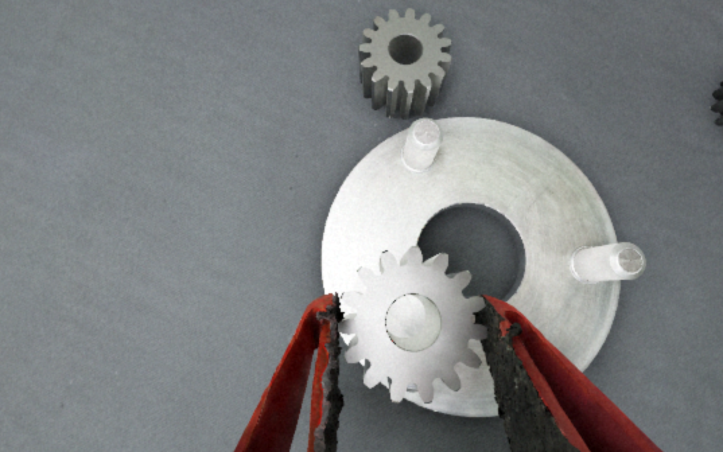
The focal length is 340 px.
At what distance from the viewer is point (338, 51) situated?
18.2 centimetres

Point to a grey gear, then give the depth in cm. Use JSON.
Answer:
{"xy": [446, 319], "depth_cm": 9.2}

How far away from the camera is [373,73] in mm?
158

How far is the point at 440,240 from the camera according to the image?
0.162 meters

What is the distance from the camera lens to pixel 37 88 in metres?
0.184

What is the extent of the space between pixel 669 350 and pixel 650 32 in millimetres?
166

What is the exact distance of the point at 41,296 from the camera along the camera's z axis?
0.164 meters

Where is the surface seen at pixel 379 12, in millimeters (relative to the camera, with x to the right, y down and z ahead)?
(10, -116, 186)

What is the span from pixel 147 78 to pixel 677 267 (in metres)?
0.282

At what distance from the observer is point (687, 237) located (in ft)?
0.520

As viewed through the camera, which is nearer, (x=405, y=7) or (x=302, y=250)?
(x=302, y=250)

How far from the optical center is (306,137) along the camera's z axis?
174mm

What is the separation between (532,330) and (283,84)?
163mm

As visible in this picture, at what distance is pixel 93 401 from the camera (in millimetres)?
155

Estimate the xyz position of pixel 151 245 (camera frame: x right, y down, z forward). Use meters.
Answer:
(-0.100, 0.010, 0.167)

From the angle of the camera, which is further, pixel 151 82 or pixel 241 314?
pixel 151 82

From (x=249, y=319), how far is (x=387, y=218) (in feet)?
0.260
